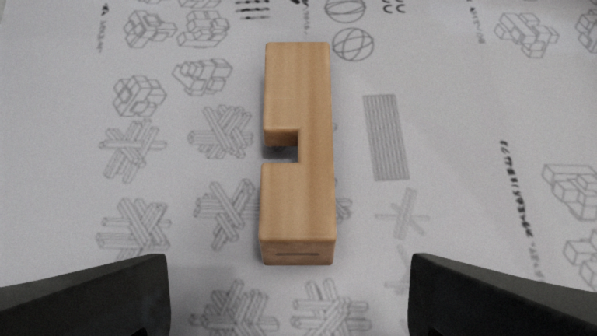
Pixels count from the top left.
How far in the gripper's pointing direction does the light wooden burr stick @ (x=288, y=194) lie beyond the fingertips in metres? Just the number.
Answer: 0.039
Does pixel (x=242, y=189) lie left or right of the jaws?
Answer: left
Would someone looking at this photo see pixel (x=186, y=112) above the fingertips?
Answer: yes
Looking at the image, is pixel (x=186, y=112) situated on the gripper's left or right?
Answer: left
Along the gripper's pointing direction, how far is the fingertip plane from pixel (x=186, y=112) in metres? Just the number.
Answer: 0.079
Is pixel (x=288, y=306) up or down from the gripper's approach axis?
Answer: down
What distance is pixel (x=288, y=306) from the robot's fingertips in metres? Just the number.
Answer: 0.044
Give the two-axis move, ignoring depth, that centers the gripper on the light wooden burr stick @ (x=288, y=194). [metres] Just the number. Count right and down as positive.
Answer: (-0.001, -0.003)
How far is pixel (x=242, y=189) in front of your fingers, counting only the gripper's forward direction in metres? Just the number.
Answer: 0.060
